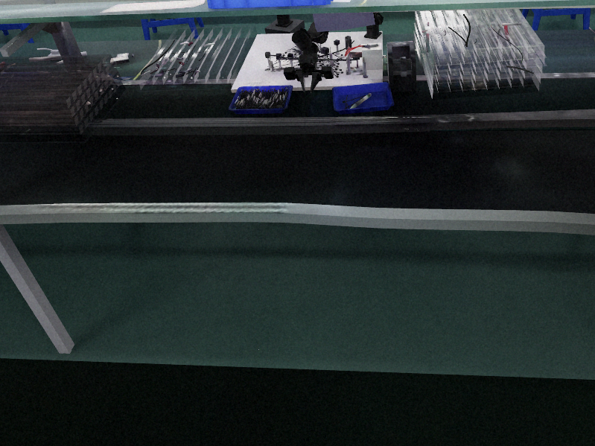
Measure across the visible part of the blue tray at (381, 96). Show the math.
Actual size ≈ 22.5 cm
Edge pixels: (333, 101), (392, 95)
Apparent size = √((392 - 333)² + (101 - 95)²) = 59 px
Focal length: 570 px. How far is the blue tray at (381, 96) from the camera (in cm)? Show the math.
Depth = focal length × actual size / apparent size = 570 × 22.5 / 59 = 217.4 cm
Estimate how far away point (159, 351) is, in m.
2.247
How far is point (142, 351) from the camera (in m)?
2.252
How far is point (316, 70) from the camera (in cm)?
216.4
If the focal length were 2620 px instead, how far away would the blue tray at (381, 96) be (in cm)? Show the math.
Depth = focal length × actual size / apparent size = 2620 × 22.5 / 59 = 999.2 cm
